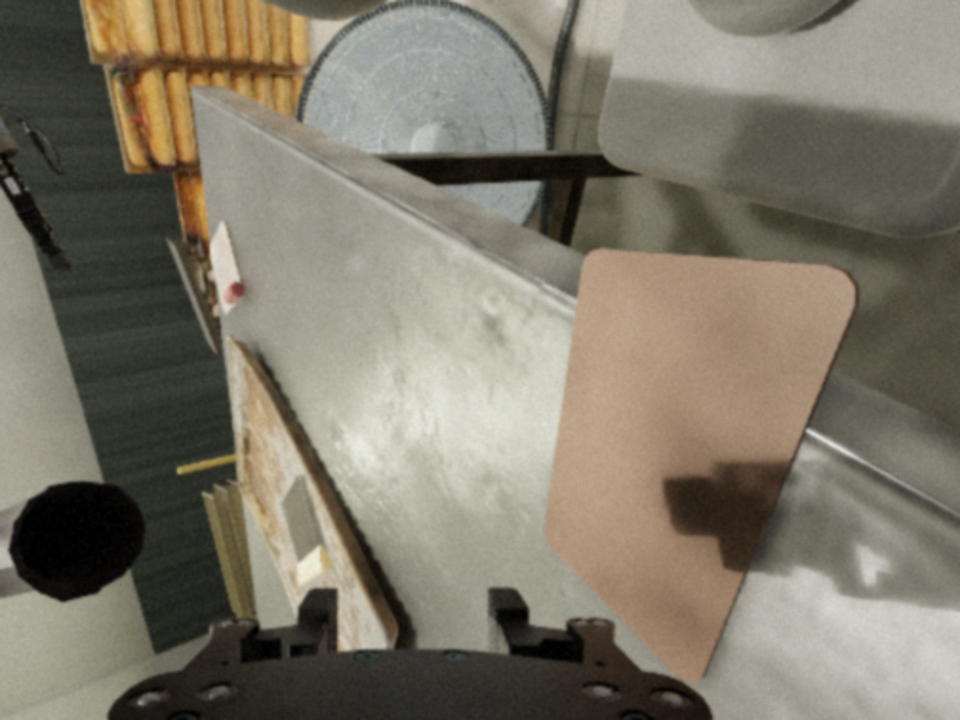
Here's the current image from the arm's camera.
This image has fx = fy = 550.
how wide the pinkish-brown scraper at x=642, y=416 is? 8.4 centimeters
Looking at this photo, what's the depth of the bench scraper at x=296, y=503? 67.0 centimeters
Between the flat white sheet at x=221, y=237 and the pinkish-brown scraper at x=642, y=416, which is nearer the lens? The pinkish-brown scraper
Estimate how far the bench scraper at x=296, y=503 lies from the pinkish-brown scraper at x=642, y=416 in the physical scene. 54.3 centimeters
